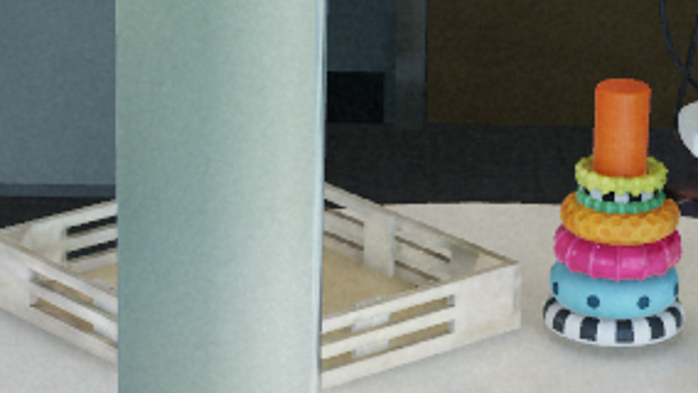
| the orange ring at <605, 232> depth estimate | 2.44m |
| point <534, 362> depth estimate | 2.44m |
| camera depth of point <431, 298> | 2.44m |
